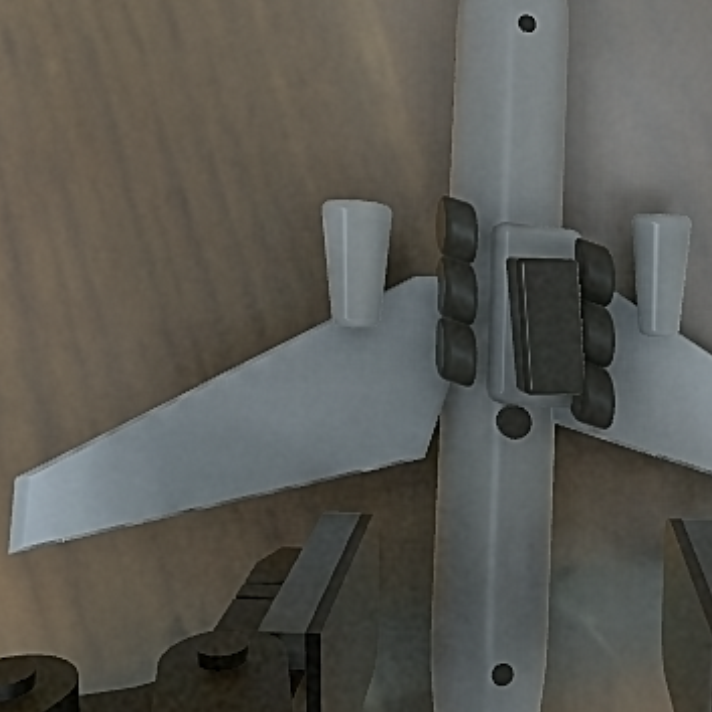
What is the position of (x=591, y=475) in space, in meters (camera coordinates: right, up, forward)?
(0.037, -0.019, 0.176)

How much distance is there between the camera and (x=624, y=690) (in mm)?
182

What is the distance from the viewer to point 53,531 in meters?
0.148

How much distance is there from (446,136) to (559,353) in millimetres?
43

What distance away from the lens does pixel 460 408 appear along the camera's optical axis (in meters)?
0.152

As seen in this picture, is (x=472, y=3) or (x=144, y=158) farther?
(x=144, y=158)

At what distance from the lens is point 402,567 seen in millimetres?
184

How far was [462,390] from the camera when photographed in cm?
15.2

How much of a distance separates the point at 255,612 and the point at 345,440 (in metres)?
0.027

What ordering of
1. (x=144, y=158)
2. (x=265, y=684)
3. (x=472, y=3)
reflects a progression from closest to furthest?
(x=265, y=684) → (x=472, y=3) → (x=144, y=158)

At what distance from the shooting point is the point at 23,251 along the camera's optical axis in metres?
0.183

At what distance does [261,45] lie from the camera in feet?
0.557

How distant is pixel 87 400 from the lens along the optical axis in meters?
0.186

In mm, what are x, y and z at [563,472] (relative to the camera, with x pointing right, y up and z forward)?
(33, -18, 176)

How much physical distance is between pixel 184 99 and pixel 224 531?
68 millimetres

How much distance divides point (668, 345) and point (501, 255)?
30 mm
